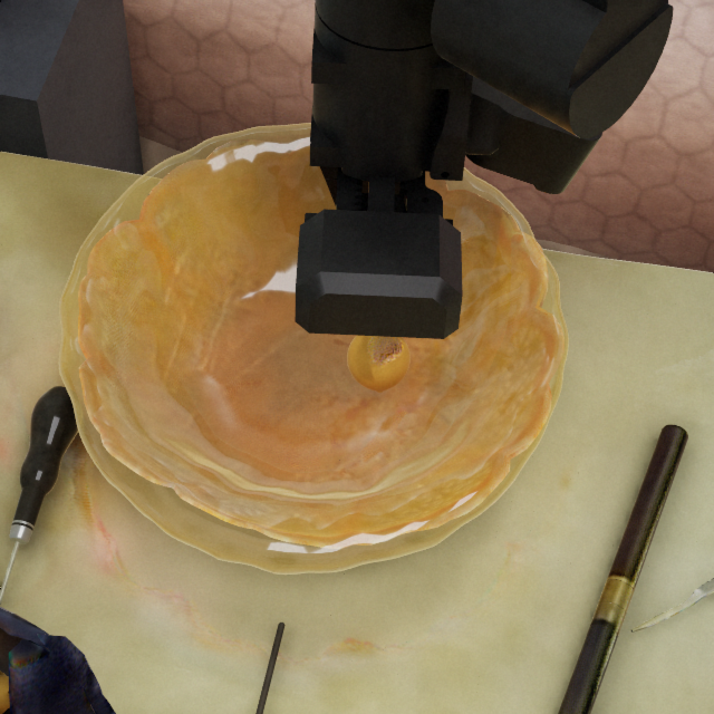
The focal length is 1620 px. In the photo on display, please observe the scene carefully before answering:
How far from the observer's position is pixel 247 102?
3.400 ft

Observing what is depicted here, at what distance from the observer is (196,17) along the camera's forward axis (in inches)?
39.35

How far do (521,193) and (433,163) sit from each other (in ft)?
1.354

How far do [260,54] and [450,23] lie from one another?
0.471m

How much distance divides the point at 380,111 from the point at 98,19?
37.2cm

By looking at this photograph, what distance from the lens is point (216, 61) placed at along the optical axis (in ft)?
3.335

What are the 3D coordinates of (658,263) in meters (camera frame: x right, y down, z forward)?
(0.195, -0.060, 1.047)

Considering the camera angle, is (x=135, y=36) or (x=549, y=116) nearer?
(x=549, y=116)

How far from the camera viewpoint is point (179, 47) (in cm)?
101.6

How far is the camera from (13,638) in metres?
0.635

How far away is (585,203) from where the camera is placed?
1.022 meters

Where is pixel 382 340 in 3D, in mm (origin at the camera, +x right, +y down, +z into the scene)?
(11, -7, 709)

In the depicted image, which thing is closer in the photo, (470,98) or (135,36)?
(470,98)

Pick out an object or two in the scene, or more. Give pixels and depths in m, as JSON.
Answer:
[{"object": "black handled awl", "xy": [58, 421], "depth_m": 0.718}, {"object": "thin dark rod", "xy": [263, 700], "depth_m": 0.669}, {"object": "gourd", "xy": [377, 359], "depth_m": 0.707}]

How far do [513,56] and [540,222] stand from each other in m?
0.518

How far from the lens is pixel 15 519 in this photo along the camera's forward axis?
27.63 inches

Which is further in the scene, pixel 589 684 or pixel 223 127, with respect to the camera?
pixel 223 127

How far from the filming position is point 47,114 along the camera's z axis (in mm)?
868
